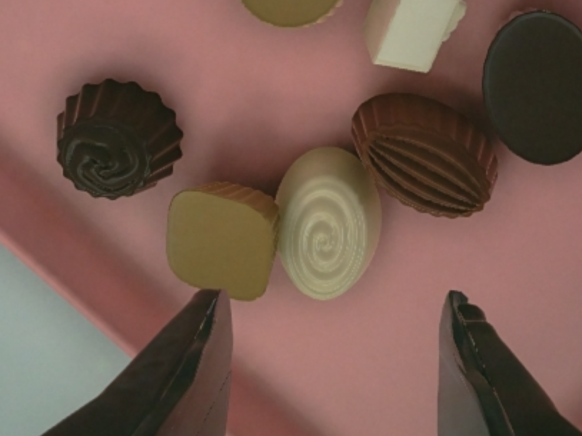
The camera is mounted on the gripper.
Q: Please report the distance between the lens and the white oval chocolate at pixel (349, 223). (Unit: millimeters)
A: 250 millimeters
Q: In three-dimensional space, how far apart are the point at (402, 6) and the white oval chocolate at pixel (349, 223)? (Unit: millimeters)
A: 59 millimeters
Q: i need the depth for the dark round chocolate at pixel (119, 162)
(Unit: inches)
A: 9.5 inches
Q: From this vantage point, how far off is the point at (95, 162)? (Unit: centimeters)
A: 24.1 centimeters
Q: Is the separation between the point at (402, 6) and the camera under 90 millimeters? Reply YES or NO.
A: NO
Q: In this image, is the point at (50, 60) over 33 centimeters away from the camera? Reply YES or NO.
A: NO
